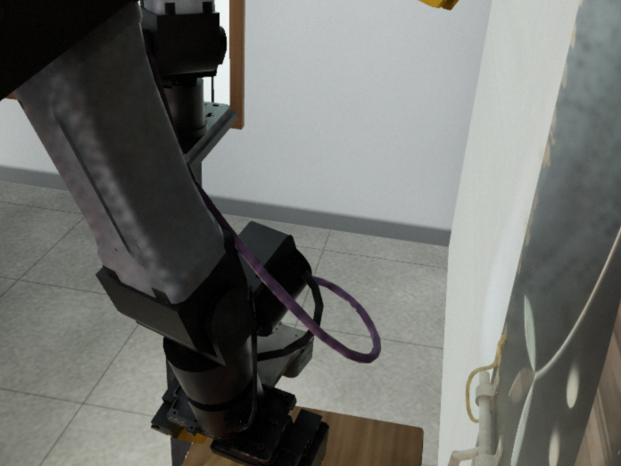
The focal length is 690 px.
distance camera the point at (310, 438)
Answer in a sentence. -> It's roughly 57.2 cm from the lens.
Give an estimate of the distance between the point at (84, 86) and the point at (203, 130). Tell me briefly. -> 49.5 cm or so.
How far from the camera would you say the point at (54, 29) is? Answer in a sentence. -> It's about 26.0 cm away.
Is the point at (178, 411) more distant from the camera than 20 cm? (Y/N) -> Y.
How far are the point at (178, 411) and the point at (310, 438) from each other? Tell me briefly. -> About 11.1 cm.
Depth of the point at (552, 465) from the viewer? Answer in a sentence. -> I'd say 56.7 cm.
How far does the camera sit from the point at (84, 86)? Answer in a sentence. -> It's roughly 30.0 cm from the lens.
is the point at (203, 130) closer than 43 cm to the camera
(Y/N) -> N.
